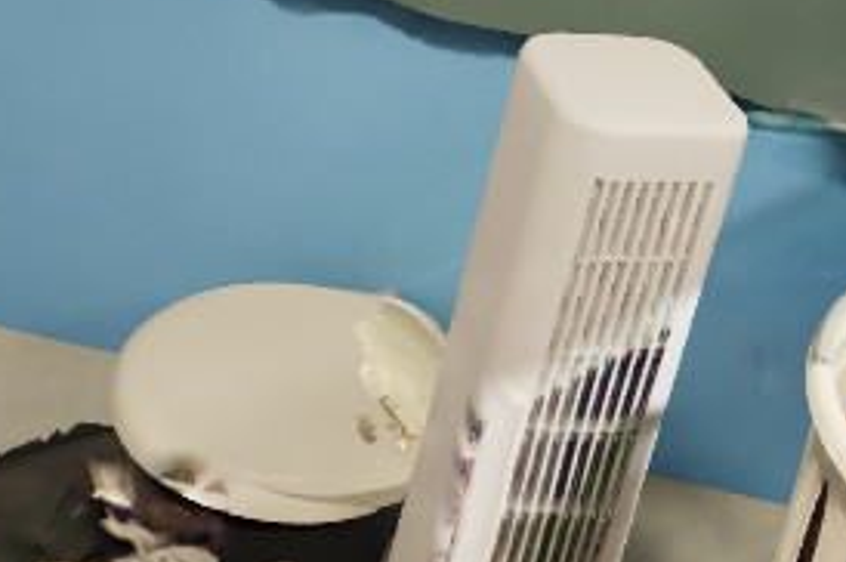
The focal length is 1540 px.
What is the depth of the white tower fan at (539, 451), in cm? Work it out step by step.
Actual size: about 15.5 cm
Edges: (426, 414), (642, 485)
Size in the image = sqrt((642 - 426)^2 + (485 - 414)^2) = 227 px
Depth = focal length * actual size / size in the image = 1540 * 15.5 / 227 = 105.2 cm
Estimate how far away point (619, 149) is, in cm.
85.0
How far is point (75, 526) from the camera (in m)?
1.388
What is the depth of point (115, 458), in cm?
148.6
